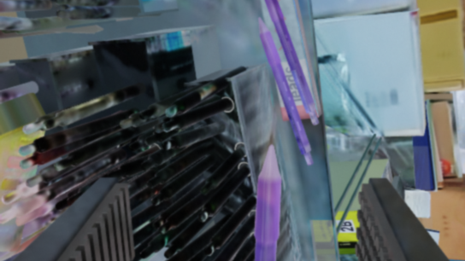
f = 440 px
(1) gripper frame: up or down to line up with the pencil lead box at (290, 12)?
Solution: Up.
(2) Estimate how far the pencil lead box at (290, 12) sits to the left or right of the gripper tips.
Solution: 0.023 meters right.
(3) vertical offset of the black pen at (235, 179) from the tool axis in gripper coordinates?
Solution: 0.094 meters down.
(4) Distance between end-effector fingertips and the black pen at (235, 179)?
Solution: 0.235 meters.
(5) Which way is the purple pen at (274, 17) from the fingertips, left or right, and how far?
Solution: 0.009 meters right.
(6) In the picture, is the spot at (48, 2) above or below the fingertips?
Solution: Above.
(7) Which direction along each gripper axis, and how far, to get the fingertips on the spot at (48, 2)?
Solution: 0.191 meters left; 0.040 meters up; 0.293 meters forward.
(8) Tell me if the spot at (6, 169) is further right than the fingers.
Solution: No.
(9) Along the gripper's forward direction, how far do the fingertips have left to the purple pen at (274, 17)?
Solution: 0.288 meters.
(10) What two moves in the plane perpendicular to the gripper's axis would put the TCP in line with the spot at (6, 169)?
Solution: 0.166 meters left; 0.059 meters down.
